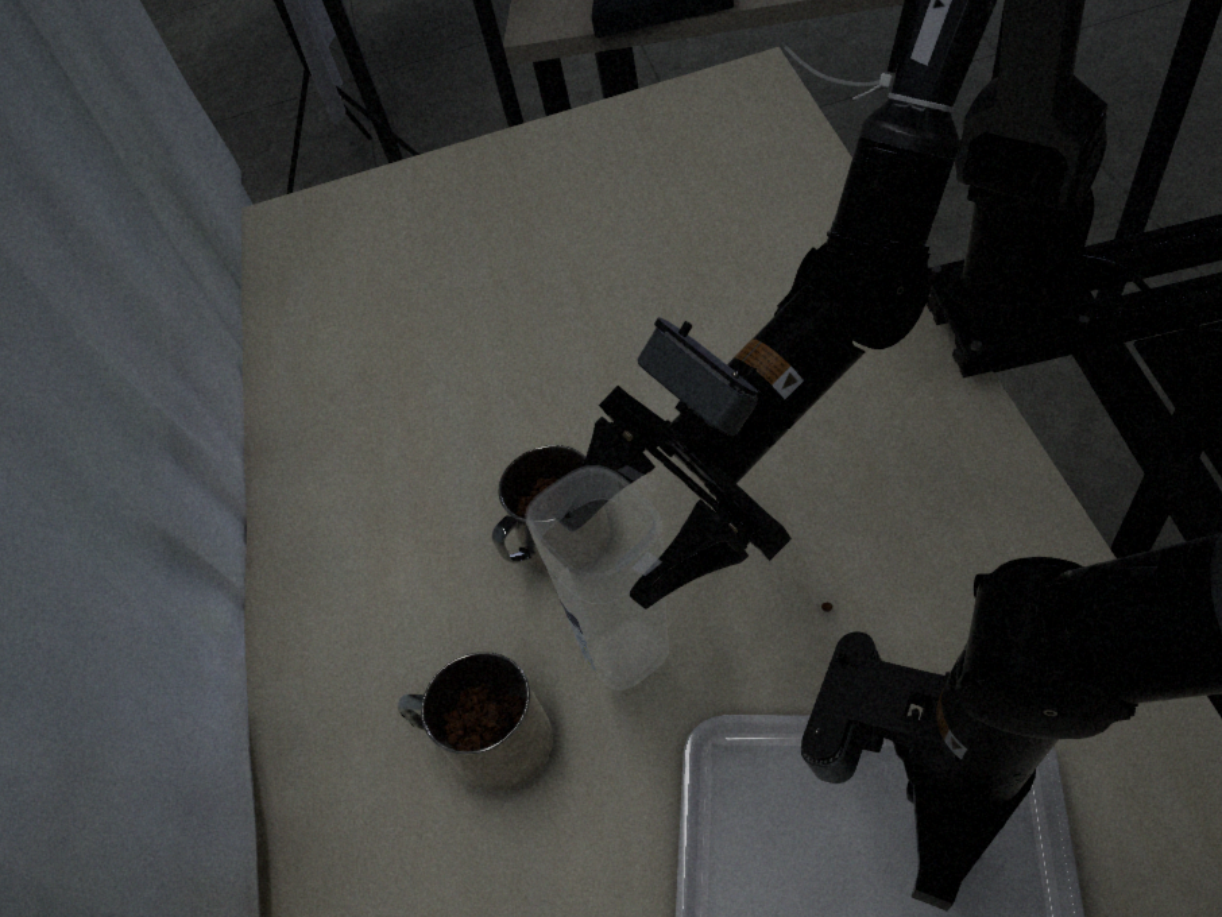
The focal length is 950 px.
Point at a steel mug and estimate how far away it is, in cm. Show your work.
Position in the image: (495, 766)
Edges: (439, 671), (539, 770)
Size in pixels = √((539 - 439)² + (770 - 671)²) = 141 px
Real size ≈ 10.7 cm
Distance = focal length · real size / size in pixels = 950 · 10.7 / 141 = 72.1 cm
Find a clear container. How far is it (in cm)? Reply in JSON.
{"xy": [592, 553], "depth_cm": 56.4}
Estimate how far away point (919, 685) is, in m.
0.502
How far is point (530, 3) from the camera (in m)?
1.371
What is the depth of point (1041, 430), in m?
1.737
